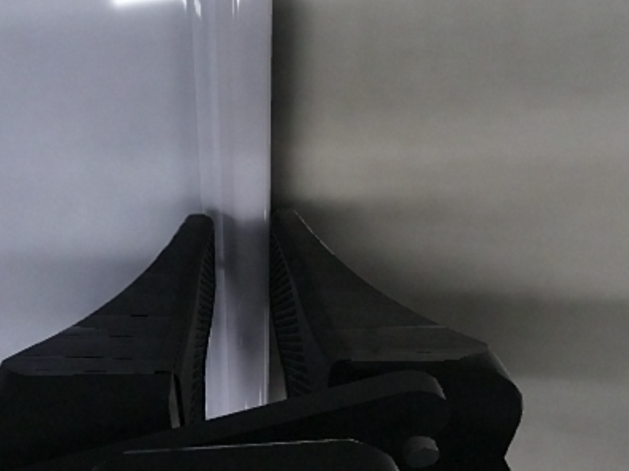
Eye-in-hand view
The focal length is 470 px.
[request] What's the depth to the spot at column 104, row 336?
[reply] About 2.5 inches.
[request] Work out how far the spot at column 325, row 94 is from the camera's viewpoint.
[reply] About 4.3 inches.
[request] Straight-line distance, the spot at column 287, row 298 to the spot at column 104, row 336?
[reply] About 1.6 inches.
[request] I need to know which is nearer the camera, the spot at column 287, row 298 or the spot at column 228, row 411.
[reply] The spot at column 287, row 298.
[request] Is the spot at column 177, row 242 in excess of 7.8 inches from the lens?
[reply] No.
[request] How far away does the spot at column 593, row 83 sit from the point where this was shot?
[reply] About 4.0 inches.
